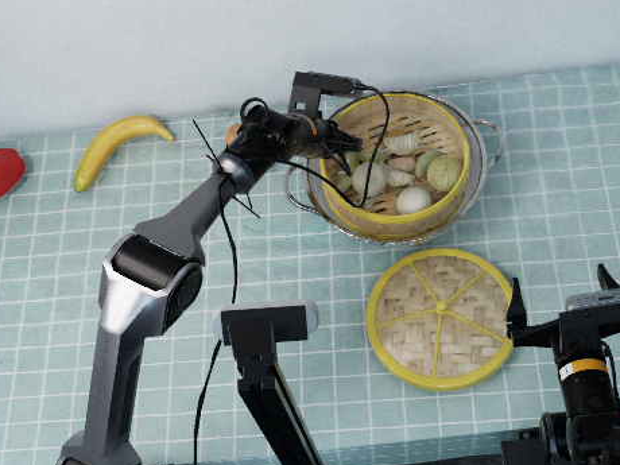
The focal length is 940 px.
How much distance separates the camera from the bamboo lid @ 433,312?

1.32 metres.

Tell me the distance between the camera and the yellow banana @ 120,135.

1.56 metres.

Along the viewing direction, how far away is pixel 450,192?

1.34 metres.

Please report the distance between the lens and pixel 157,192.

1.53 metres.

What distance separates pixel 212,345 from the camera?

1.39 metres.

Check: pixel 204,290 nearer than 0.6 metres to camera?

No.

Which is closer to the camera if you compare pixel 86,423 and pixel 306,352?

Pixel 86,423.

